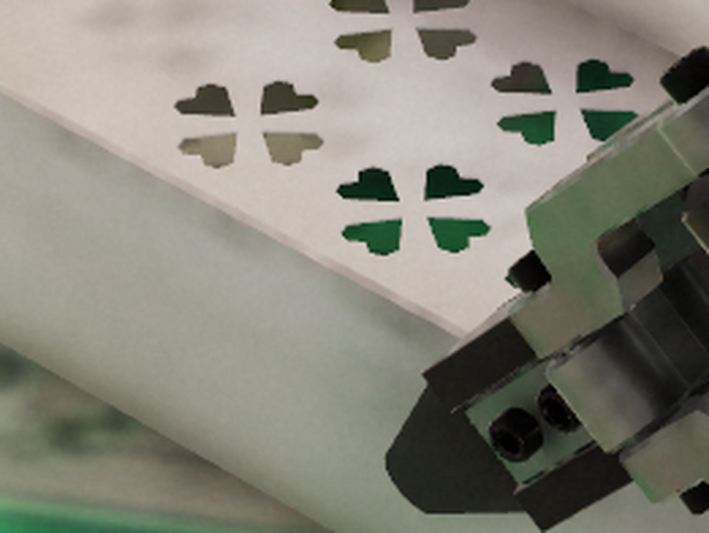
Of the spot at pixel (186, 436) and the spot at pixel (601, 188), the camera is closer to the spot at pixel (601, 188).
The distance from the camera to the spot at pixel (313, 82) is 0.649 metres.
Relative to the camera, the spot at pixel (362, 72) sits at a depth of 0.651 metres.
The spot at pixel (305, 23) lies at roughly 0.660 metres from the camera.
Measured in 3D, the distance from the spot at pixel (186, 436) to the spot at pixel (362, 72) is 0.071 metres.
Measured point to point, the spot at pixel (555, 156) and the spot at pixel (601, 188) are 0.173 metres apart.
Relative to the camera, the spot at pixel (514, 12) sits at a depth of 0.662 metres.
